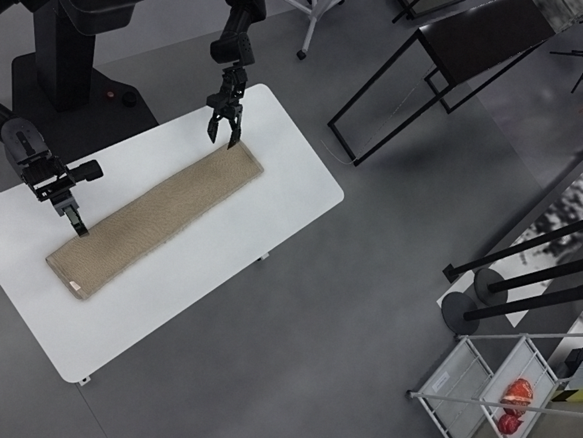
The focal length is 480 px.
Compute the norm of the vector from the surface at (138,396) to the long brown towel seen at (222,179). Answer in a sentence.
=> The real-world distance between the surface at (138,396) and the long brown towel seen at (222,179) is approximately 1.08 m.
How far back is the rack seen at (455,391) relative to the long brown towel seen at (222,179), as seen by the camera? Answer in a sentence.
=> Measured from the camera, the rack seen at (455,391) sits behind the long brown towel seen at (222,179) by 0.99 m.
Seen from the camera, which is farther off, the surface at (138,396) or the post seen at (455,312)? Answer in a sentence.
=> Out of the surface at (138,396) and the post seen at (455,312), the one further from the camera is the post seen at (455,312).
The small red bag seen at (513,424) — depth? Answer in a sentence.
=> The small red bag seen at (513,424) appears at a camera distance of 2.25 m.
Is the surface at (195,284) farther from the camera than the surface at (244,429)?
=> no
